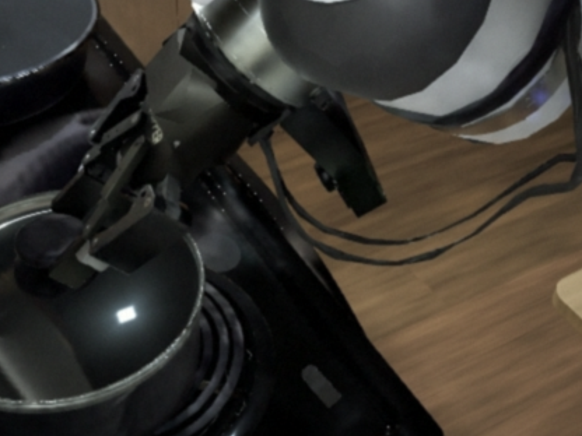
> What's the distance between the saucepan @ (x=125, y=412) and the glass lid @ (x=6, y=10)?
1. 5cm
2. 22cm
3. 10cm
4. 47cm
4
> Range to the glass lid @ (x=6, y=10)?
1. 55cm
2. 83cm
2
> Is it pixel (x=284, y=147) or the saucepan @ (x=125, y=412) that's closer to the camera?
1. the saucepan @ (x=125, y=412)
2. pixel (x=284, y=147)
1
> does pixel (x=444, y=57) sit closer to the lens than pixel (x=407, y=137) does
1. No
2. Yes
2
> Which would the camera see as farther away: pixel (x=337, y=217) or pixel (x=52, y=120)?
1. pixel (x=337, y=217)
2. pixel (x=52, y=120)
1
